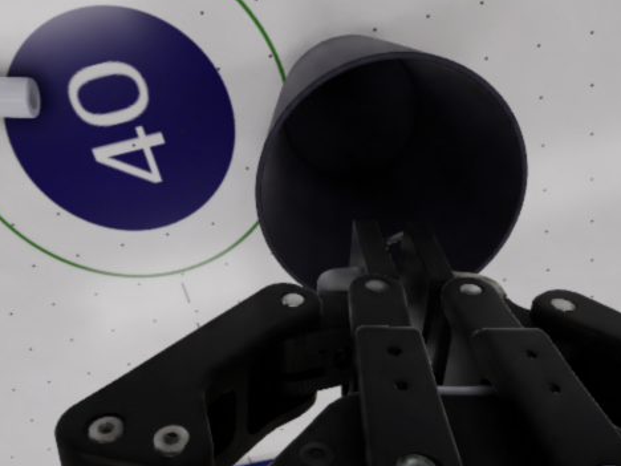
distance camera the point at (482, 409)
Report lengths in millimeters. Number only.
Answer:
98
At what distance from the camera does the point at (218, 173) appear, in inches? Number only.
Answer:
12.2
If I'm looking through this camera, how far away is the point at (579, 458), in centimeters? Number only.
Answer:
7.9
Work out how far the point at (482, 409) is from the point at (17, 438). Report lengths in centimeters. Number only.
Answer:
36.8
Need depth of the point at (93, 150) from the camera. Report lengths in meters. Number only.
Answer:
0.301
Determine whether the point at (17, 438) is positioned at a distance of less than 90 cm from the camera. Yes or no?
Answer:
yes
